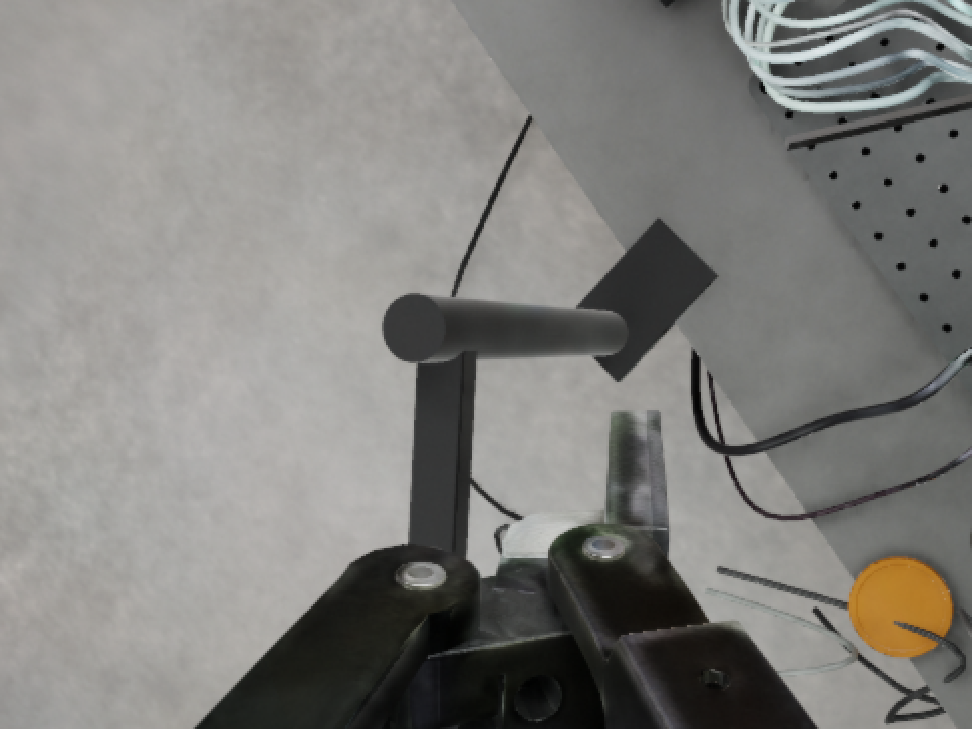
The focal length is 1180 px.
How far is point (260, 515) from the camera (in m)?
1.934
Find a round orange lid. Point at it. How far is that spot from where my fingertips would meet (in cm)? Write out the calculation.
Where the fingertips would meet: pixel (811, 474), depth ≈ 17.1 cm
Round orange lid: pixel (896, 591), depth ≈ 80.3 cm
Forward = object depth - fingertip depth = 80.3 - 17.1 = 63.2 cm
Right of the fingertips ≈ 17.6 cm
Down from the fingertips ≈ 11.7 cm
Distance = sqrt(forward^2 + right^2 + down^2) = sqrt(63.2^2 + 17.6^2 + 11.7^2) = 66.6 cm
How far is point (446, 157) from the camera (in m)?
1.807
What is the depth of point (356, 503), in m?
1.881
